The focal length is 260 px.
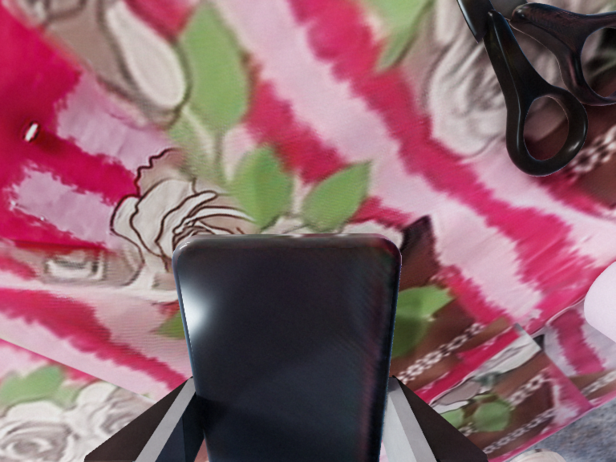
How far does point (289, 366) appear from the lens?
0.326ft

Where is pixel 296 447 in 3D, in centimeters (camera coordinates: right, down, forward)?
(-0.5, 9.4, 11.3)

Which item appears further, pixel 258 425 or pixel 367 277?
pixel 258 425

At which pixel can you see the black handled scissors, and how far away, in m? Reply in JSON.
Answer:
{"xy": [564, 30], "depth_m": 0.101}

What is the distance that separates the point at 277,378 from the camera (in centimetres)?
10.1

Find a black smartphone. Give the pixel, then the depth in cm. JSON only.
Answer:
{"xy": [298, 357], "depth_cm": 9.8}

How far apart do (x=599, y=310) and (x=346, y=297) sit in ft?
0.613

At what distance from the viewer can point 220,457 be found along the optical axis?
11.5 cm

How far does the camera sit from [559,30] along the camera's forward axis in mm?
100

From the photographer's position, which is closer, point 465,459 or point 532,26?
point 465,459

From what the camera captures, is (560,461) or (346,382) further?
(560,461)

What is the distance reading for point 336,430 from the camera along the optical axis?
0.360 feet

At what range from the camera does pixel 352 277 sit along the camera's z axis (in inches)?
3.45

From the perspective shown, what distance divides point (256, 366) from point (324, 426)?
0.041 m

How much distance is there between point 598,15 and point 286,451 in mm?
217

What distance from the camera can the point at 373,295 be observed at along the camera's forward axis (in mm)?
90

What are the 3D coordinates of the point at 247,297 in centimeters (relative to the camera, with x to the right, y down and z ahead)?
(-2.1, 2.3, 9.0)

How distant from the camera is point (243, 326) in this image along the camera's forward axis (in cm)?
9.4
